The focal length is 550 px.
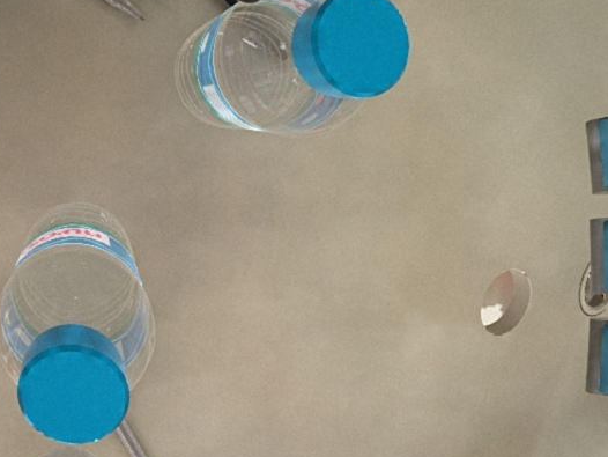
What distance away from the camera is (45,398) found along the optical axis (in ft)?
0.424

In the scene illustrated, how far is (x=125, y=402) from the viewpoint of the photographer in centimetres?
13.8

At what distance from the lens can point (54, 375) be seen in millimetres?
129

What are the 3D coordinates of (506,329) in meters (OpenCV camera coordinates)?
(0.166, 0.083, 0.421)

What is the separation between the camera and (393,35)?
14.6 centimetres

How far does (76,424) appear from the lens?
0.134 meters

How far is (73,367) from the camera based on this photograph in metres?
0.131

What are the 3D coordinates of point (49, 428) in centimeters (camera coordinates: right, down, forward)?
(-6.9, 5.5, 13.1)

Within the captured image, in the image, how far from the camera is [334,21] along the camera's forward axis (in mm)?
138

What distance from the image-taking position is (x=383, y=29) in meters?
0.144

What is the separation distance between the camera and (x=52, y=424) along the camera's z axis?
0.131 metres

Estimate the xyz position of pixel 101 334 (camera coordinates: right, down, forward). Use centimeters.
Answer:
(-5.8, 3.1, 14.7)
